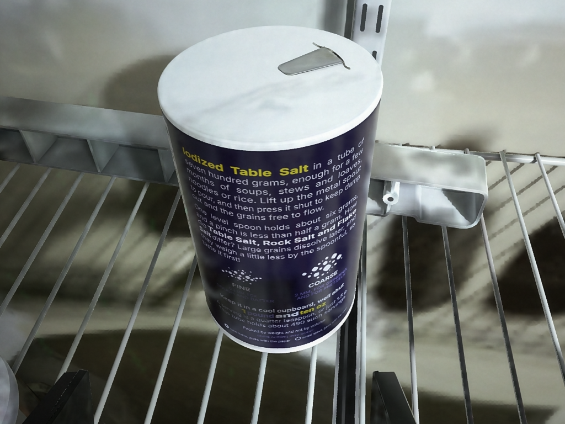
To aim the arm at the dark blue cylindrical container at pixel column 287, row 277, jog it 0.017 metres right and 0.009 metres up.
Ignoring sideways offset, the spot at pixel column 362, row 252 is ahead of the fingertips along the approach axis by 0.158 metres.
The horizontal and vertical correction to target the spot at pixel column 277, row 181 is 0.013 metres right and 0.056 metres up.
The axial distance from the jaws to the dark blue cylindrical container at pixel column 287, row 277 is 0.066 metres.
